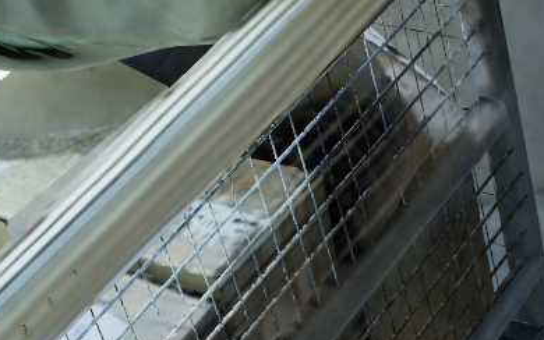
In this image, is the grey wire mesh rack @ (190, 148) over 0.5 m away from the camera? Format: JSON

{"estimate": true}

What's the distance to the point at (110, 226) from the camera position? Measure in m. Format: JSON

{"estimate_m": 1.12}

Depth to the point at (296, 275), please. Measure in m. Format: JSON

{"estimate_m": 1.31}

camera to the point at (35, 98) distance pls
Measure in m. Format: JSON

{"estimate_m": 1.50}

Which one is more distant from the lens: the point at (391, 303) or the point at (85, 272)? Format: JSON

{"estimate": "point at (391, 303)"}

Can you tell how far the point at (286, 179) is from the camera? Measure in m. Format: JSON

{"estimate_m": 1.33}

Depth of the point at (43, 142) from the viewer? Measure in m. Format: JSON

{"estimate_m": 1.46}

